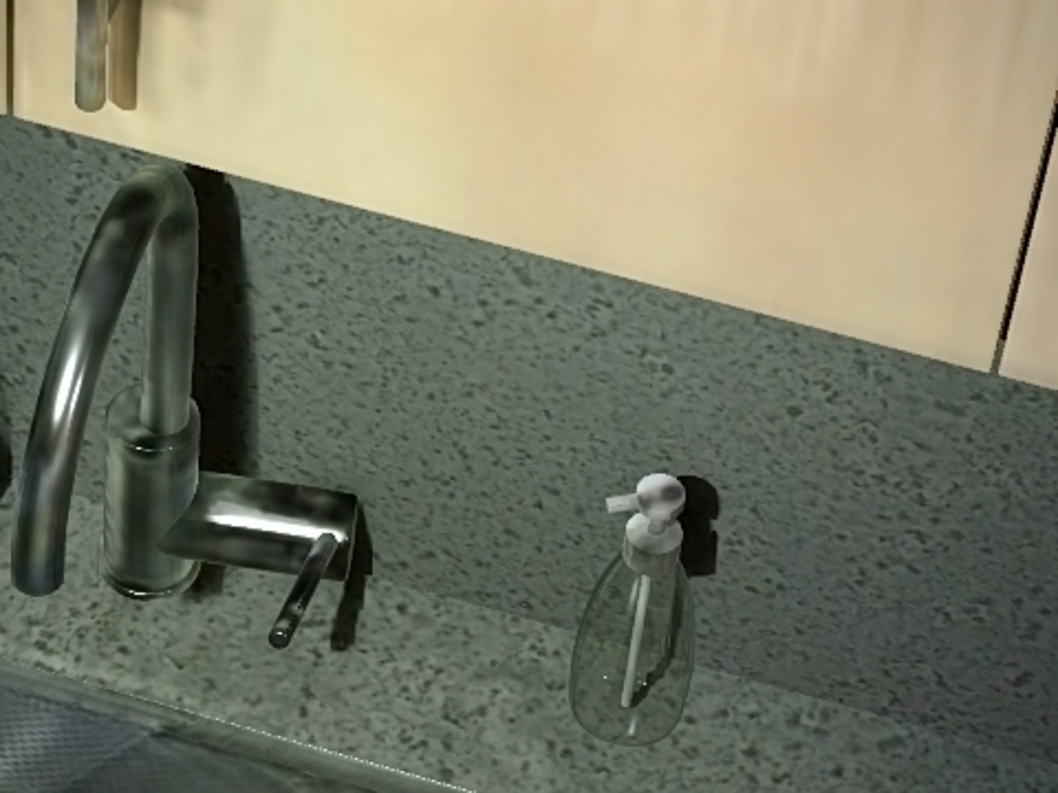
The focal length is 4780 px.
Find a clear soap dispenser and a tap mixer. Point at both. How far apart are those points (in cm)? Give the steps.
Clear soap dispenser: pixel (640, 646), depth ≈ 237.5 cm
Tap mixer: pixel (318, 514), depth ≈ 245.0 cm
Gap in the image plane ≈ 17.3 cm
Depth gap = 245.0 − 237.5 = 7.5 cm
Distance = √(gap in the image plane² + depth gap²) = √(17.3² + 7.5²) = 18.9 cm
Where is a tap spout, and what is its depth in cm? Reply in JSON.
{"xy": [131, 219], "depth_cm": 218.3}
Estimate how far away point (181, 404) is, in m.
2.395
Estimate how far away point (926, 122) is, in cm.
175.7
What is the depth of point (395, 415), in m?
2.409
